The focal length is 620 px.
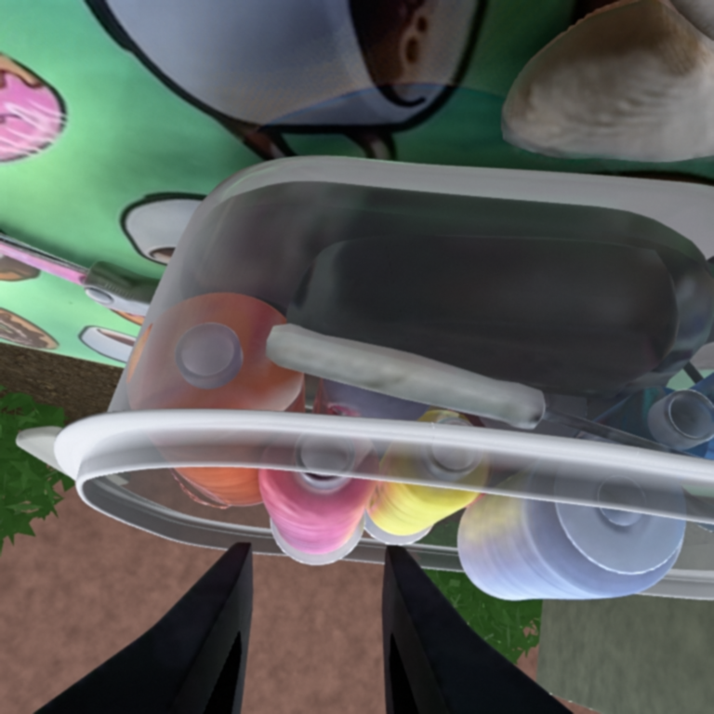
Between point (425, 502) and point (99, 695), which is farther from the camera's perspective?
point (425, 502)

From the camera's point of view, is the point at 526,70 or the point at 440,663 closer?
the point at 440,663

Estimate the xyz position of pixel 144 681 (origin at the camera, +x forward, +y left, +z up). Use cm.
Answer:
(6.4, 2.2, -3.4)

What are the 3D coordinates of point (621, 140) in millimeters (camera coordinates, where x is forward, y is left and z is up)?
(91, -38, 31)

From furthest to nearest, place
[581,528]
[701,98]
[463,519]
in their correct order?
[463,519] → [581,528] → [701,98]

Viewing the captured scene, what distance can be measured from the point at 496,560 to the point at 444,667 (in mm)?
66

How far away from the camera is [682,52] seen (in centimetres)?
7.9

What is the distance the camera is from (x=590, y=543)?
0.106 m

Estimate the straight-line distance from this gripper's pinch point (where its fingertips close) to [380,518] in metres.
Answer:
0.039

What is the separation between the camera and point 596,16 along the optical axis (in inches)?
3.32

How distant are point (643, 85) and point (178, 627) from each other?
3.62 inches

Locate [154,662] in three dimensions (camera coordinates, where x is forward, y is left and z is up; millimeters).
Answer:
(68, 22, -33)

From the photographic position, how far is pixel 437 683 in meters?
0.066

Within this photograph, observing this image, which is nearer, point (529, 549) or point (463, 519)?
point (529, 549)

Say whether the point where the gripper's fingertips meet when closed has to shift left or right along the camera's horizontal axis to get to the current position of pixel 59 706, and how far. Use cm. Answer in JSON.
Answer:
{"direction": "left", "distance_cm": 2.2}

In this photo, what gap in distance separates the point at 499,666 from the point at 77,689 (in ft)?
0.146

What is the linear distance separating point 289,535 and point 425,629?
0.179ft

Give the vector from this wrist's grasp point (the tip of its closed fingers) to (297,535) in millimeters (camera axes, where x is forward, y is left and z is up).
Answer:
(11, 5, 3)

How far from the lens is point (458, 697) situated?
63 millimetres

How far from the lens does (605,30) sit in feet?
0.273

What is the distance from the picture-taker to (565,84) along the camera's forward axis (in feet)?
0.291

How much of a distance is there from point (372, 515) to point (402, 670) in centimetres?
5.9

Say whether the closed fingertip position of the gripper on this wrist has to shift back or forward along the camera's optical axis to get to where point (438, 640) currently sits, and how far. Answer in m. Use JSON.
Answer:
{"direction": "back", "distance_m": 0.038}

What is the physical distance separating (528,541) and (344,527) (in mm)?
35

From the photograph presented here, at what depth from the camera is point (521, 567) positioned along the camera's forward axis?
121 mm

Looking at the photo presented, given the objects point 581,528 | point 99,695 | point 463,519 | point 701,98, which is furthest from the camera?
point 463,519

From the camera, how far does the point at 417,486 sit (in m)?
0.116
